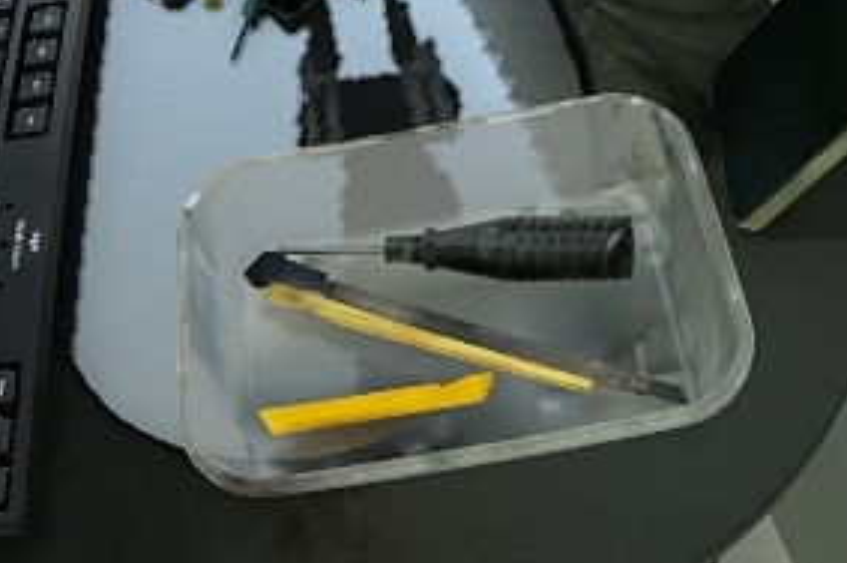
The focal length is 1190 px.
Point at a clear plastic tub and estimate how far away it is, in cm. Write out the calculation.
Pixel: (249, 354)
Endpoints: (176, 345), (726, 245)
Size in pixels = sqrt((726 - 176)^2 + (345 - 245)^2) = 559 px
Physical size ≈ 17.3 cm
Depth = focal length * physical size / size in pixels = 1190 * 17.3 / 559 = 36.8 cm
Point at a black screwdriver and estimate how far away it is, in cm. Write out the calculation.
Pixel: (486, 241)
Endpoints: (272, 250), (634, 250)
Size in pixels = 634 - 272 = 362 px
Physical size ≈ 12.3 cm
Depth = focal length * physical size / size in pixels = 1190 * 12.3 / 362 = 40.4 cm
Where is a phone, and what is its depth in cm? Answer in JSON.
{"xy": [839, 10], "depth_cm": 36.5}
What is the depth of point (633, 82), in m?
0.447
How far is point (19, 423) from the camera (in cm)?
38.0
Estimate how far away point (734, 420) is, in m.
0.359
